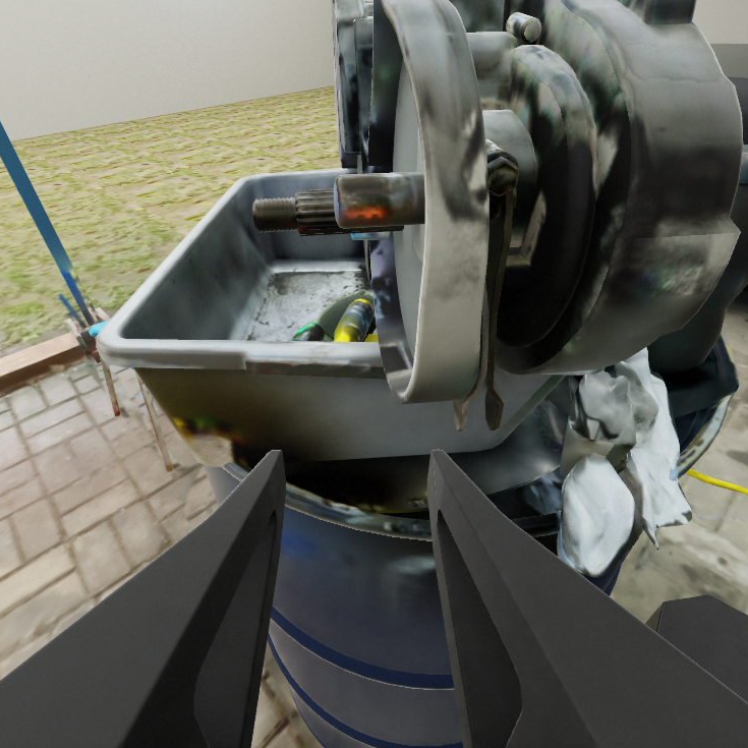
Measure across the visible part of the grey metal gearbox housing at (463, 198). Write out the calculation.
True span ≈ 14.9 cm
Opposite edges: (260, 198), (734, 198)
Span in pixels = 734 − 260 = 474 px
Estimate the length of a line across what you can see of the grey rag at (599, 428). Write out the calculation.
True span ≈ 4.5 cm
Opposite edges: (572, 401), (625, 454)
Span in pixels = √((625 − 572)² + (454 − 401)²) = 75 px
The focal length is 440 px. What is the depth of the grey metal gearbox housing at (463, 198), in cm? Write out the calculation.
Distance = focal length × true span ÷ span in pixels = 440 × 14.9 ÷ 474 = 13.8 cm
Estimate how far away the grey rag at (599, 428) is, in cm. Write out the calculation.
Distance = focal length × true span ÷ span in pixels = 440 × 4.5 ÷ 75 = 26.4 cm
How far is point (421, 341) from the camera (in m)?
0.126
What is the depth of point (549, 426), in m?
0.354
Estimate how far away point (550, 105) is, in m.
0.136
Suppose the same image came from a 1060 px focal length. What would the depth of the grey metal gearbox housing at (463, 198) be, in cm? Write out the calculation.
Distance = focal length × true span ÷ span in pixels = 1060 × 14.9 ÷ 474 = 33.3 cm
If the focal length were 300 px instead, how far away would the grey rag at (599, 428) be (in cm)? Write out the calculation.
Distance = focal length × true span ÷ span in pixels = 300 × 4.5 ÷ 75 = 18.0 cm
